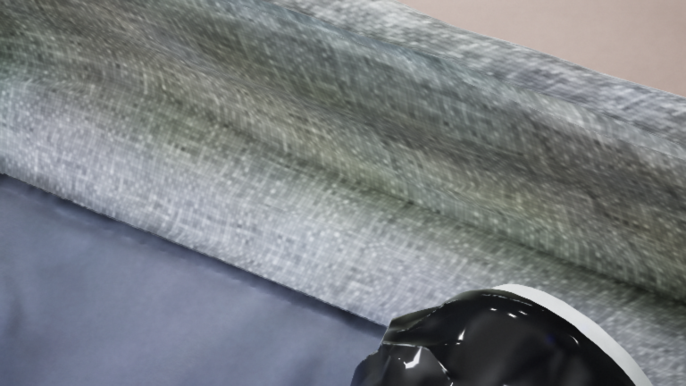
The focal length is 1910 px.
Work out how far pixel (661, 328) is from the camera's viewpoint. (Unit: centimetres)
Answer: 40 cm from the camera.
Compute the norm of the vector from pixel (33, 80) to pixel (408, 255). (Unit: centimetres)
Answer: About 12 cm apart.
Need depth of pixel (33, 80) from the camera. (Unit: centimetres)
Answer: About 49 cm.
Give the 3D distance separating pixel (290, 111) and pixel (296, 344). (Unit: centimetres)
Answer: About 5 cm.
Can you tell how far pixel (290, 111) is from the camera (centimetres)?
Answer: About 44 cm.
Camera-to-pixel (296, 344) range (centimetres)?
Answer: Roughly 44 cm from the viewpoint.
Calculate the distance from pixel (661, 328) to pixel (280, 324). (Unit: centimetres)
Answer: Best guess: 9 cm.
